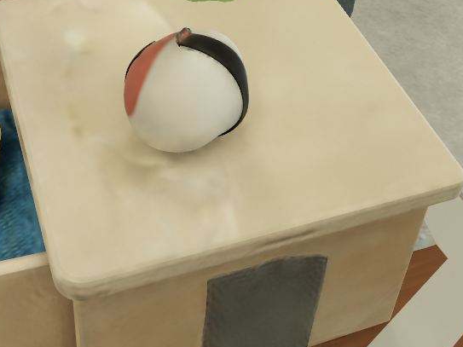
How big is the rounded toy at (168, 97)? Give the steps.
True size ~ 4.3 cm
Edges: (127, 116), (243, 64)
Size in pixels = sqrt((243 - 127)**2 + (116 - 64)**2) = 127 px
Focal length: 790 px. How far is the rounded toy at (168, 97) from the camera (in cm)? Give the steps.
Distance from the camera = focal length * true size / size in pixels = 790 * 4.3 / 127 = 26.7 cm
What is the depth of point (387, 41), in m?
1.678
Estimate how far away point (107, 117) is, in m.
0.286
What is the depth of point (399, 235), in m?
0.313
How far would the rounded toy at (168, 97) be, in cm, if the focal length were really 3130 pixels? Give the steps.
Distance from the camera = focal length * true size / size in pixels = 3130 * 4.3 / 127 = 106.0 cm
